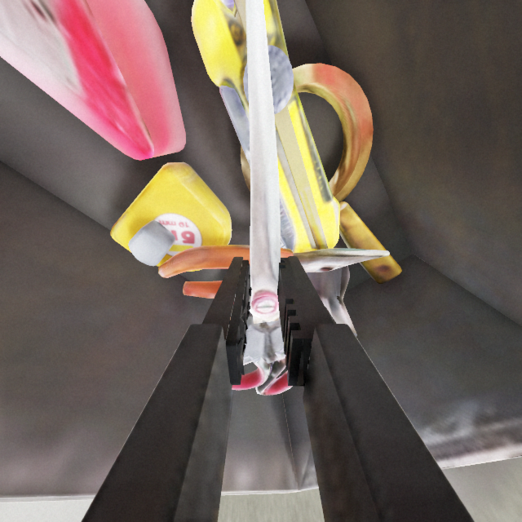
To point straight at the tape roll near [356, 113], the robot's hand shifts in its camera picture up.
The remaining forward travel before the fingers are even with the tape roll near [356, 113] is 7 cm.
The lateral offset of the tape roll near [356, 113] from the gripper fingertips is 5 cm right.
